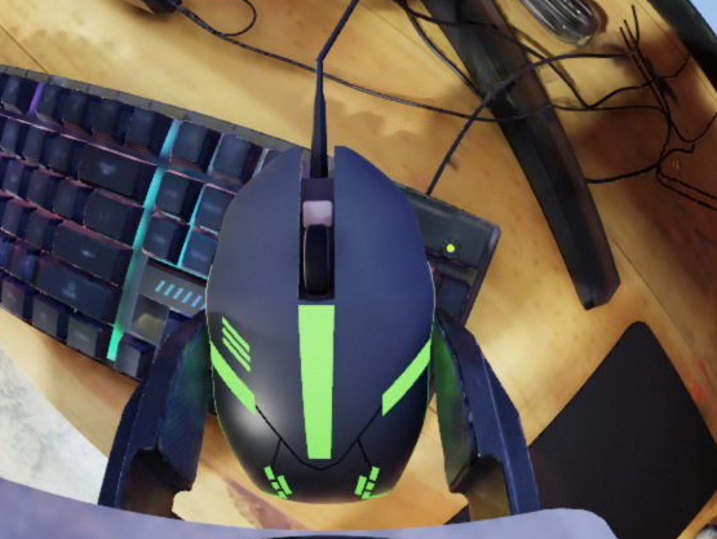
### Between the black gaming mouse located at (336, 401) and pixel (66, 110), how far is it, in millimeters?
168

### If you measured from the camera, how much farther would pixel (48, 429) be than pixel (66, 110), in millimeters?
779

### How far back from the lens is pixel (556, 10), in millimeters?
171

